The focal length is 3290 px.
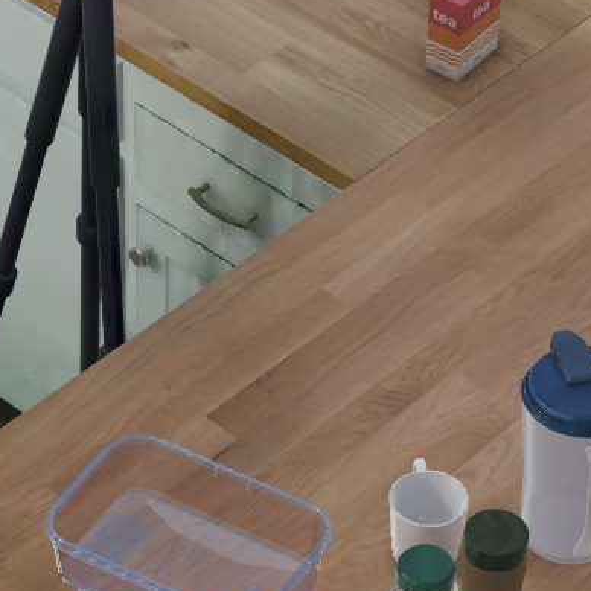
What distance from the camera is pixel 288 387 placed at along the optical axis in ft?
12.162

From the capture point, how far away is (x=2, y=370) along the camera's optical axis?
4.802 m

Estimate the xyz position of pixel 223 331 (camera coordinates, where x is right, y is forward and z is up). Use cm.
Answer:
(-8.3, 377.4, -4.1)

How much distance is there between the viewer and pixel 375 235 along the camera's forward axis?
390.6 centimetres

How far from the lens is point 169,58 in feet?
13.616

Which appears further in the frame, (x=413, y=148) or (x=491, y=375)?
(x=413, y=148)

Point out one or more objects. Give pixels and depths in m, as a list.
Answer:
- clear plastic container (171, 556): 3.503 m
- drawer (172, 154): 4.245 m
- pitcher (573, 489): 3.431 m

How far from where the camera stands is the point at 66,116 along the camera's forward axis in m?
4.379

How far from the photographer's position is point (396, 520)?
345.0 cm

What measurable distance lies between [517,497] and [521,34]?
833 millimetres

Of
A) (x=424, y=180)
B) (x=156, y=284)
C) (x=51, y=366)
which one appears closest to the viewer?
(x=424, y=180)

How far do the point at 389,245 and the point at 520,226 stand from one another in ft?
0.533

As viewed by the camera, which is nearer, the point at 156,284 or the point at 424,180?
the point at 424,180

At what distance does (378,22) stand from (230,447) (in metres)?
0.801

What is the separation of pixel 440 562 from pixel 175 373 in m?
0.580

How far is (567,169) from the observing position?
400.6 cm

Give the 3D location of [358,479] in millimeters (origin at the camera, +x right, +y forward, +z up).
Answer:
(69, 3602, -201)

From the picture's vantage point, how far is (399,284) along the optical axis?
3.842 meters
